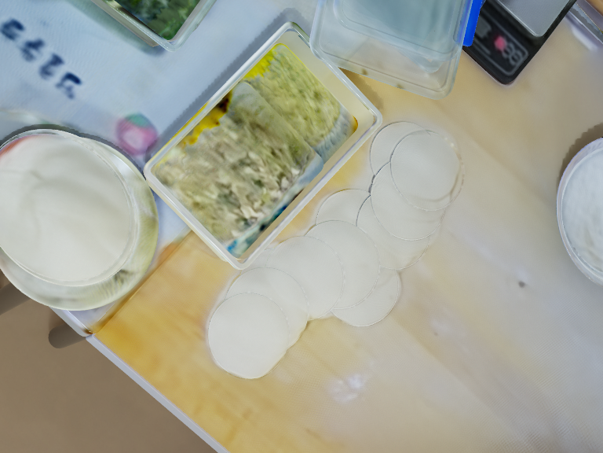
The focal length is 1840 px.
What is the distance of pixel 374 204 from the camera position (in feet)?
8.131

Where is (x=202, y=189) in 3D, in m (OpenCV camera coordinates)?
(-0.126, -0.047, 2.341)

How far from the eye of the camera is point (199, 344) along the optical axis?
237.3 centimetres

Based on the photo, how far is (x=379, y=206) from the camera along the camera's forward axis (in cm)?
248.0

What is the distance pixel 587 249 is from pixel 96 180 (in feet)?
2.283

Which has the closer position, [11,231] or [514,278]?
[11,231]

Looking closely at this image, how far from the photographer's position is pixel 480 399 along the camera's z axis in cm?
249.5

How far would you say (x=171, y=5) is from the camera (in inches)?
92.12

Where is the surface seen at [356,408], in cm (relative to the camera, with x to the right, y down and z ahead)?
(7.3, 24.1, 243.3)

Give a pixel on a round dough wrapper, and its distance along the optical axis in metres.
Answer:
(356, 288), 2.451 metres

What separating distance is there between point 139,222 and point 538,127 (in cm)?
60.4

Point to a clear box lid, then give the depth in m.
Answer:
(393, 71), 2.417 m

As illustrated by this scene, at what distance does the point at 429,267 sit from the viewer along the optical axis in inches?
98.33

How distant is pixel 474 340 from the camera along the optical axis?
2.505 metres

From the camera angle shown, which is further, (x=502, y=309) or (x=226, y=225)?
(x=502, y=309)

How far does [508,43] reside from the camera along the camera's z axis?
100.89 inches

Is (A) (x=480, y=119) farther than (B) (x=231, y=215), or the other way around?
(A) (x=480, y=119)

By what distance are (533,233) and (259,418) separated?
47.8 cm

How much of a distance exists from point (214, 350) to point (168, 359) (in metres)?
0.063
